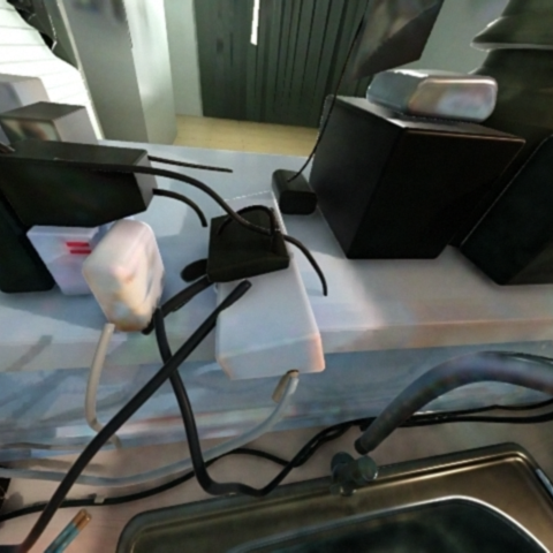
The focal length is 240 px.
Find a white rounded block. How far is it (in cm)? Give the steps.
Position in the image: (136, 262)
Edges: (106, 232), (151, 314)
Size in the image = √((151 - 106)² + (314 - 232)²) = 94 px
Physical size ≈ 6.3 cm
Depth = focal length × physical size / size in the image = 240 × 6.3 / 94 = 16.1 cm
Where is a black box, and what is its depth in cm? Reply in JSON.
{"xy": [400, 187], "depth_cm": 22.3}
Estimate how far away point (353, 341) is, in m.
0.22
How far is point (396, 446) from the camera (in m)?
0.36
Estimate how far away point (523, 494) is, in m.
0.34
